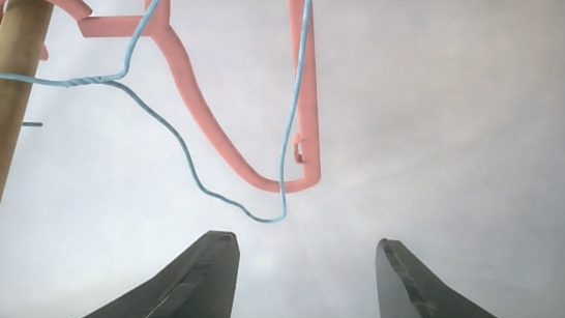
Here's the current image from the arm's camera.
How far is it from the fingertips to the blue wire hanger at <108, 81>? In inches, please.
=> Approximately 9.2 inches.
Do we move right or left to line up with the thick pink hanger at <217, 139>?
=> Left.
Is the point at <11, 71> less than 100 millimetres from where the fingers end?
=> No.
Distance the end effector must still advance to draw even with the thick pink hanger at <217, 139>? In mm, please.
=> Approximately 232 millimetres.
